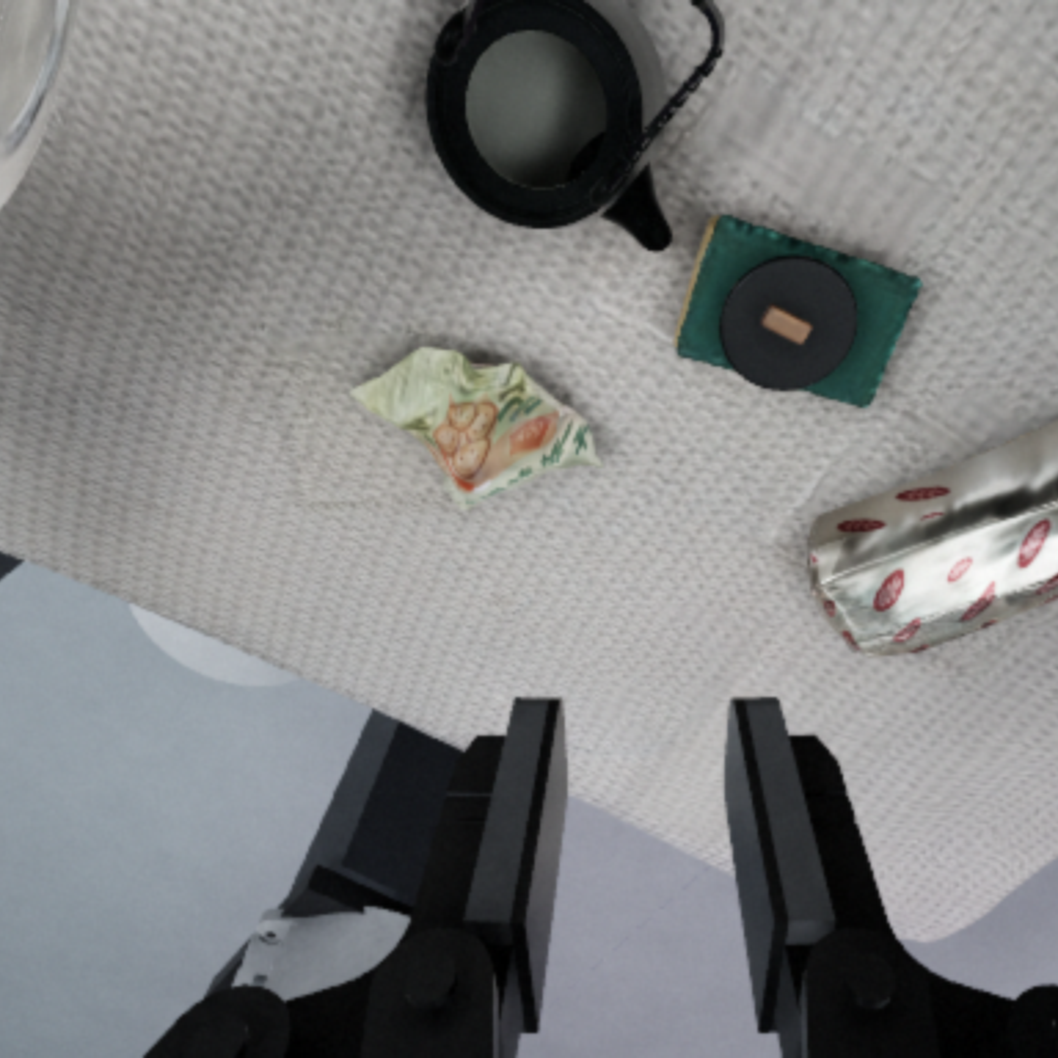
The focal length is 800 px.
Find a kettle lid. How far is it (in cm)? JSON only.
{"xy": [803, 320], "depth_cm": 33.7}
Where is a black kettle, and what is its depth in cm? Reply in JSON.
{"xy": [535, 111], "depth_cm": 33.3}
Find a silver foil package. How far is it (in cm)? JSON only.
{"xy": [1051, 502], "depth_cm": 38.4}
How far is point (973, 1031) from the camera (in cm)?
7.9
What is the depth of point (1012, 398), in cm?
39.6
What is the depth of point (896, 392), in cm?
39.6
